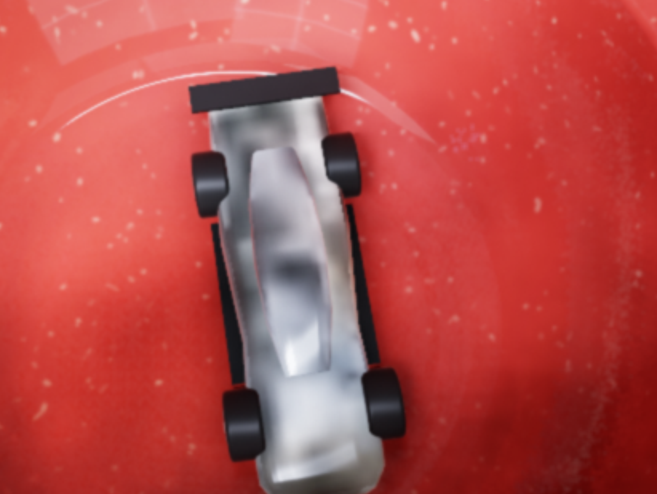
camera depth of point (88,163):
21 centimetres.
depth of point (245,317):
20 centimetres.
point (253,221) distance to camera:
20 centimetres.
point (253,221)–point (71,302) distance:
4 centimetres.
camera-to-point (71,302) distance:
21 centimetres.
